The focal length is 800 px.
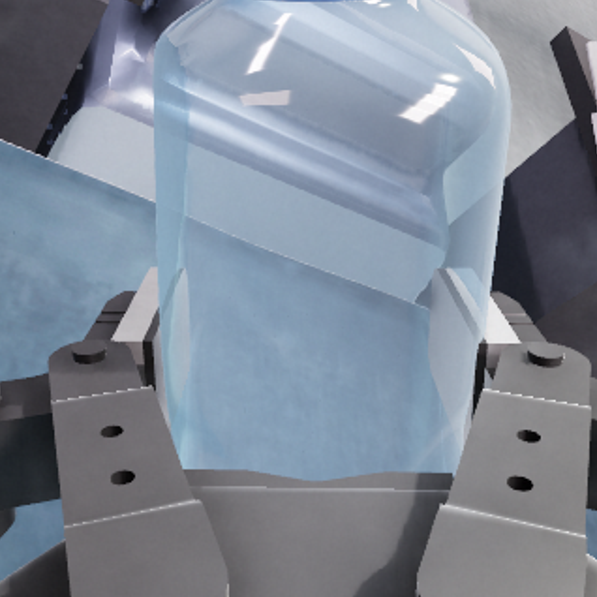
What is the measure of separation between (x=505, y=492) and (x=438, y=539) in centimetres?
1.3

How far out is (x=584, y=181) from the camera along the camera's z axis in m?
0.58

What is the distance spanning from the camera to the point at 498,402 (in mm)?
94

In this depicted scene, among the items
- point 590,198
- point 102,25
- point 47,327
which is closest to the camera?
point 47,327

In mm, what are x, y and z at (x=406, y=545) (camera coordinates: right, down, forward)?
(10, 24, 80)

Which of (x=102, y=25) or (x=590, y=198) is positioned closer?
(x=102, y=25)

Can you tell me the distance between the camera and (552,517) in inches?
2.93

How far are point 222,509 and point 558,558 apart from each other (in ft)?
0.11

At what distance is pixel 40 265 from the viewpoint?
267 mm

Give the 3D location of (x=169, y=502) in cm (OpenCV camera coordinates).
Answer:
(-1.2, 1.9, 7.6)

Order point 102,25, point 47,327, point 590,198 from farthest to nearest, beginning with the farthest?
point 590,198 > point 102,25 > point 47,327

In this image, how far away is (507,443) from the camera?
0.09 metres

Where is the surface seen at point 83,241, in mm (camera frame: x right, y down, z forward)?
(-77, -21, 282)

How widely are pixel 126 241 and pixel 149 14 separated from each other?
210 mm

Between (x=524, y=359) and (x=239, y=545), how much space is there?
0.177 ft

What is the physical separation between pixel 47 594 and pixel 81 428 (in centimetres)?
1.9

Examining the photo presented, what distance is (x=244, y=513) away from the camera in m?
0.08

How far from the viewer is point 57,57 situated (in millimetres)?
385

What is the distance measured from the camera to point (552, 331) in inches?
23.24

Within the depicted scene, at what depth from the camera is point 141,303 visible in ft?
0.45
